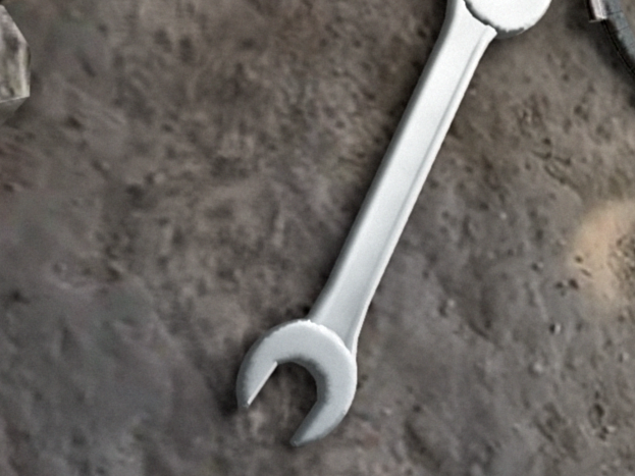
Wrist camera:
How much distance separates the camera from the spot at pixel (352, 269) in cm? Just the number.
35.9
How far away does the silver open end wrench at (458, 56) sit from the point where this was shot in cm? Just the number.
38.6
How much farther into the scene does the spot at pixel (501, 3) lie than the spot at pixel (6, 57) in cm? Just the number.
9.6
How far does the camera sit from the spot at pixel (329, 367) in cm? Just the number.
34.9
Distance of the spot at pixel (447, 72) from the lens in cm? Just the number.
38.4
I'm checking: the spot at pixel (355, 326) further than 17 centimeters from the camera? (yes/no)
yes
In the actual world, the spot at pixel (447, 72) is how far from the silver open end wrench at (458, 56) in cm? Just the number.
0.8
